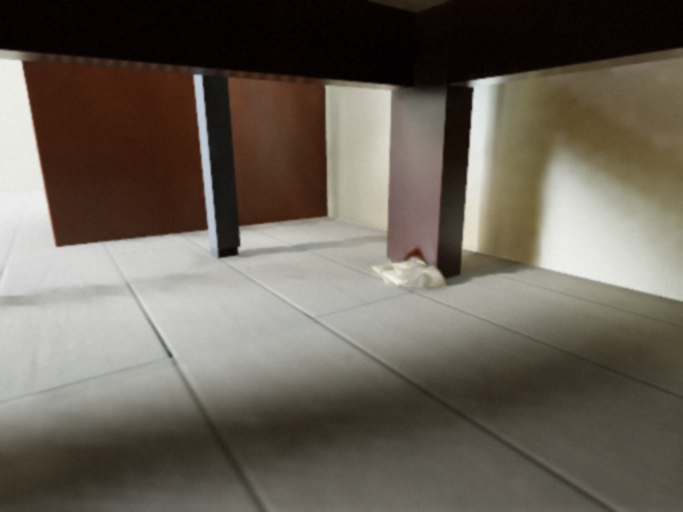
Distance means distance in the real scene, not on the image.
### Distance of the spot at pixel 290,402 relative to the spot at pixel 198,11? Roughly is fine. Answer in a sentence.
Going straight from the spot at pixel 198,11 to the spot at pixel 290,402 covers 15 in.

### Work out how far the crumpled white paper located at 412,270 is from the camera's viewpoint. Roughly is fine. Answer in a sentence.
Looking through the camera, the crumpled white paper located at 412,270 is about 24 in away.

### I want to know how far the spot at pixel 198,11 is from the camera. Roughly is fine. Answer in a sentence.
The spot at pixel 198,11 lies at roughly 16 in from the camera.

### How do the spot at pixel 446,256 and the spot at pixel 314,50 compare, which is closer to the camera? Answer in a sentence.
Between the spot at pixel 446,256 and the spot at pixel 314,50, the lens is nearest to the spot at pixel 314,50.

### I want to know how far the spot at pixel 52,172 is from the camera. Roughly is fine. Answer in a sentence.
Measured from the camera, the spot at pixel 52,172 is 32 in away.

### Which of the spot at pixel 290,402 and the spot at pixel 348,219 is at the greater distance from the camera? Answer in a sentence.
Of the spot at pixel 290,402 and the spot at pixel 348,219, the more distant from the viewpoint is the spot at pixel 348,219.

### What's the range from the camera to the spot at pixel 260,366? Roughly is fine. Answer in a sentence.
The spot at pixel 260,366 has a depth from the camera of 15 in.

